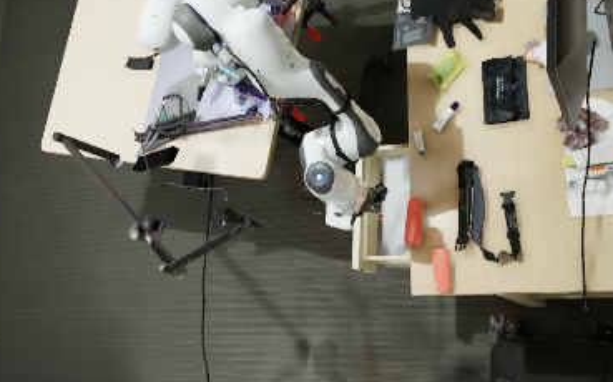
Query: In terms of distance from the camera, by what margin does point 153,115 exceed the black pouch at 497,88 in m? Round it. Reply in plain English.
Result: Depth-wise, point 153,115 exceeds the black pouch at 497,88 by 0.4 m.
Query: Depth of point 540,336 minus depth of the dark grey printed card at 412,32 in m? Round it. Reply in plain English.
Result: The range offset of point 540,336 beyond the dark grey printed card at 412,32 is 0.4 m.
Query: How far is the black strap at 474,226 from where the picture was taken in m? Round it. Reply in plain English.
Result: From where the picture was taken, the black strap at 474,226 is about 1.6 m away.
Query: How far into the scene is the yellow packet at 452,63, counting from the camera in m? Round it. Reply in plain English.
Result: The yellow packet at 452,63 has a depth from the camera of 1.8 m.
Query: I want to know how far point 186,165 is from the yellow packet at 452,63. Measure in m. Round it. Reply in plain English.
Result: Straight-line distance, point 186,165 to the yellow packet at 452,63: 0.8 m.
Query: What distance separates point 406,195 from the camera in m? Round it. Reply in plain English.
Result: In camera coordinates, point 406,195 has a depth of 2.0 m.
Query: How far would I have to move to get from the dark grey printed card at 412,32 to the black pouch at 497,88 in a straight line in m? Round it. Reply in plain English.
Result: A string stretched from the dark grey printed card at 412,32 to the black pouch at 497,88 would measure 0.3 m.
Query: So how far away from us is point 133,226 in this picture in m? Round it. Reply in plain English.
Result: The camera is separated from point 133,226 by 1.7 m.
